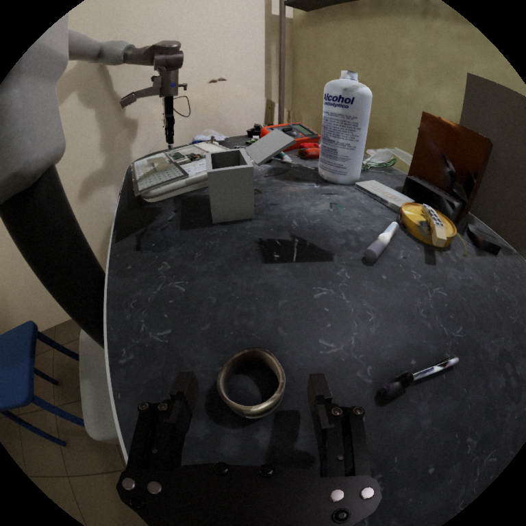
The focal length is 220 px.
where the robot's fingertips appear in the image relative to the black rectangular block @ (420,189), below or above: below
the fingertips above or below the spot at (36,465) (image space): above
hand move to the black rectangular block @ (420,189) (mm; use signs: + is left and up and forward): -283, +128, +242
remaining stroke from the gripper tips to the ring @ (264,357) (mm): 24
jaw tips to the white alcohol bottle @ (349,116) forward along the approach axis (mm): 258
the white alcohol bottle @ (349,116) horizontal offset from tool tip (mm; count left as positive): -147
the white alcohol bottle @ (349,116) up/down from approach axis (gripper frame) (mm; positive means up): +238
